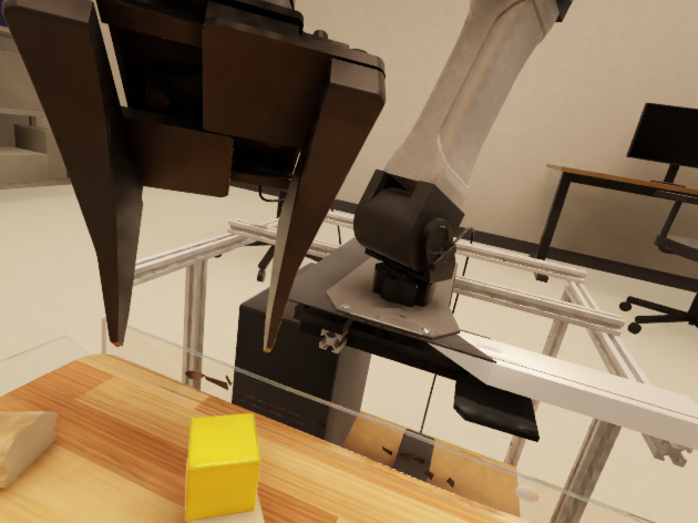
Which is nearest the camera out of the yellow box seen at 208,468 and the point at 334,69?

point at 334,69

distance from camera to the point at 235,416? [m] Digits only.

0.190

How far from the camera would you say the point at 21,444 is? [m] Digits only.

0.205

